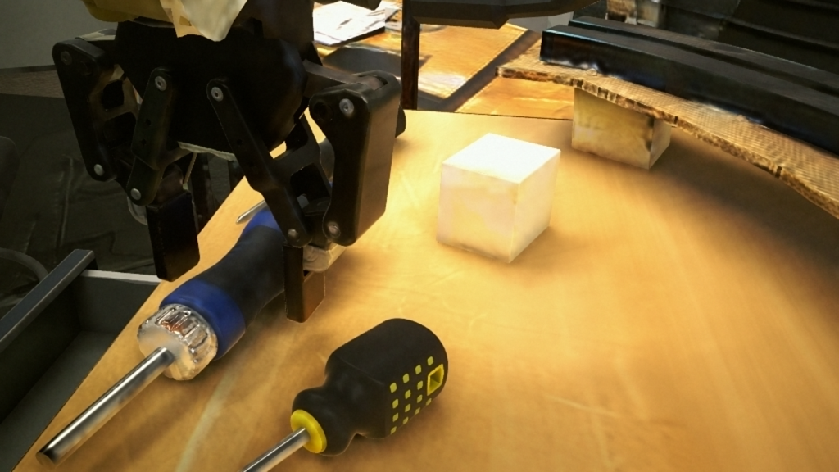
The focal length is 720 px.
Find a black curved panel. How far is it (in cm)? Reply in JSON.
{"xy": [735, 106], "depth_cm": 40.3}
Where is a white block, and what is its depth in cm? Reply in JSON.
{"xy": [495, 192], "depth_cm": 35.4}
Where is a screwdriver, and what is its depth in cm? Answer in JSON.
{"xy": [373, 364], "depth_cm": 24.6}
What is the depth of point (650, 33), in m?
0.48
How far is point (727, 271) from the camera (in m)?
0.37
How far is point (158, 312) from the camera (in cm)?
27.5
